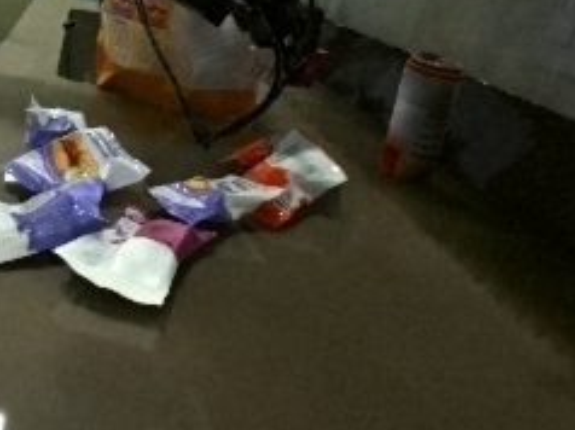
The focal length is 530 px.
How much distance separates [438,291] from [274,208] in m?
0.146

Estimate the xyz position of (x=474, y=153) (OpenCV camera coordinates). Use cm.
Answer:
(22.9, -8.0, 70.6)

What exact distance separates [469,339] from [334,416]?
0.461 ft

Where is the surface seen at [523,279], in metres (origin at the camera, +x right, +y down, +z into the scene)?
(0.196, 0.054, 0.488)

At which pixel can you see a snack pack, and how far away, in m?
(47, 225), 0.324 m

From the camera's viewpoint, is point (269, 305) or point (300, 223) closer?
point (269, 305)

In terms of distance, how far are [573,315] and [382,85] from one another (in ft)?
1.799

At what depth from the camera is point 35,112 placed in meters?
0.487

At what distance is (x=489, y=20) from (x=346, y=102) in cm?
29.4

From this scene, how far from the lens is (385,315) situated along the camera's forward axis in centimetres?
38.0

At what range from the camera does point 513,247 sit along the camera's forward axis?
54.6 cm

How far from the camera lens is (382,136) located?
2.663ft

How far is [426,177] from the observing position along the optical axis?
2.076ft

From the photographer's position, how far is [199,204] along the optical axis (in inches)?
15.38

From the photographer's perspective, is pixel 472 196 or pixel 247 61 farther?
pixel 472 196

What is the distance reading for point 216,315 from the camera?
329 millimetres

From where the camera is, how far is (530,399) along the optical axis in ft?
1.116
